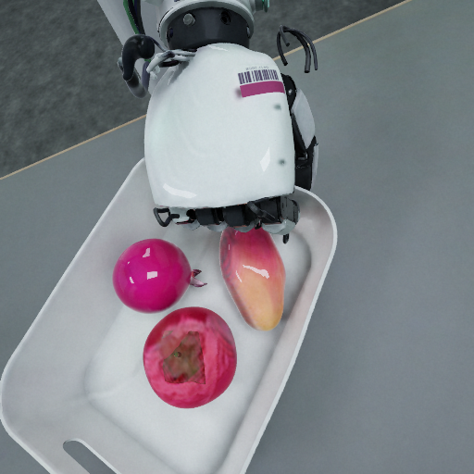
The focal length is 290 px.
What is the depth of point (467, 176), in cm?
32.7
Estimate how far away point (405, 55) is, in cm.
39.9
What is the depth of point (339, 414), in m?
0.272
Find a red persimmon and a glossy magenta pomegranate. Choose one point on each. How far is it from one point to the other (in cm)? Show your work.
Red persimmon: pixel (201, 357), depth ≈ 24.8 cm
Glossy magenta pomegranate: pixel (139, 279), depth ≈ 26.8 cm
Offset in the image plane ≈ 8.7 cm
Depth offset = 26.8 − 24.8 = 2.0 cm
Straight-line distance = √(offset in the image plane² + depth offset²) = √(8.7² + 2.0²) = 8.9 cm
